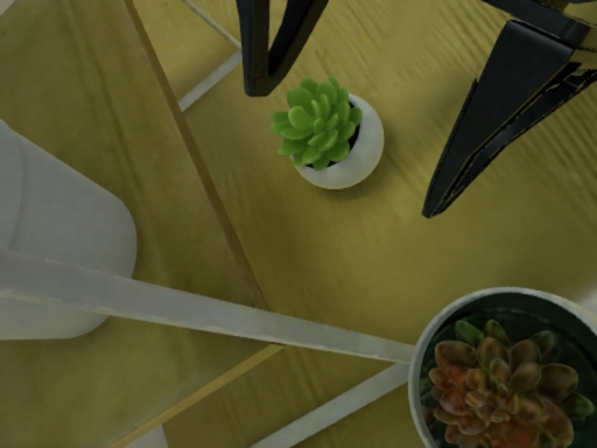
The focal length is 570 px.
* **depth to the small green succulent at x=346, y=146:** 34.3 cm.
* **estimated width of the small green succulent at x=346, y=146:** 6.9 cm.
